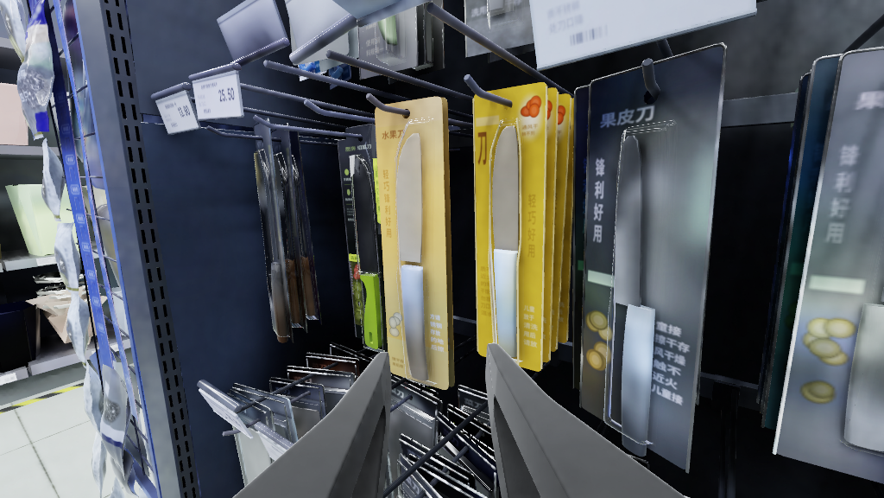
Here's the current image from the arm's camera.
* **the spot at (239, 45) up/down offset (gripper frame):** Up by 90 millimetres.
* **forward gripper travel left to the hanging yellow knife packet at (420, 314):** 201 millimetres.
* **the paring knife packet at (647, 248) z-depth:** 237 millimetres.
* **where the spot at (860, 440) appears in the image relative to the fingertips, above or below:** Below.
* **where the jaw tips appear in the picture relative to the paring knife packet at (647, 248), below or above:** Below.
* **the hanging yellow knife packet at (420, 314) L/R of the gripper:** Left.
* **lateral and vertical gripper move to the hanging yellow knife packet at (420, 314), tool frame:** Left by 13 millimetres; down by 133 millimetres.
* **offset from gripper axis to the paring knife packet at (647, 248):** Right by 134 millimetres; down by 25 millimetres.
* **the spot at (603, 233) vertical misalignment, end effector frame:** Down by 33 millimetres.
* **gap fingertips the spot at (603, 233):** 204 millimetres.
